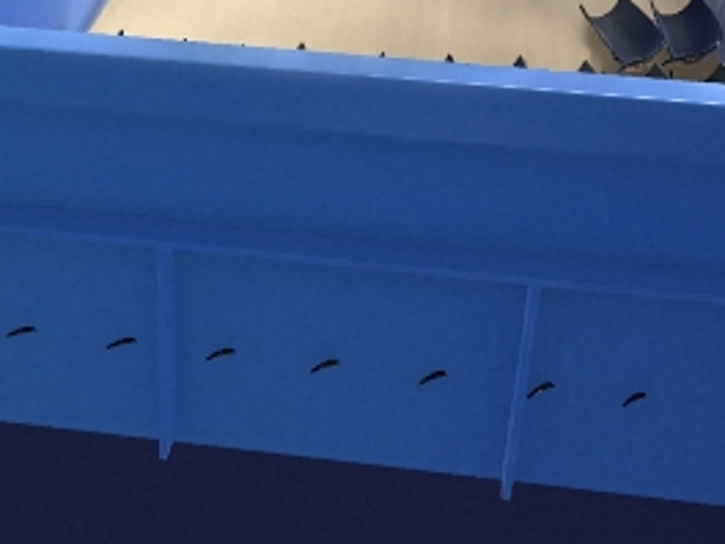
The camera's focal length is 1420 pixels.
Question: How much distance separates the camera from the dark navy curved shell at (701, 31) in millimetres?
Answer: 858 millimetres

Question: How much distance separates the camera from the point at (495, 75) in millimetres?
Answer: 453 millimetres

Question: How much distance separates the camera from the point at (237, 410) in millimetres?
Answer: 548 millimetres

Question: How much distance separates the camera from the point at (600, 405) in millimetres?
Answer: 530 millimetres

Question: How much distance separates the camera from the point at (690, 287) in millimetres?
Answer: 484 millimetres

Question: How much distance separates the camera from the point at (561, 300) in millimetres?
Answer: 507 millimetres

Question: What's the range from the camera to the point at (17, 482) in millimetres?
Answer: 592 millimetres

Question: Can you measure the dark navy curved shell at (701, 31) to the point at (196, 410) in millimetres?
Answer: 451 millimetres

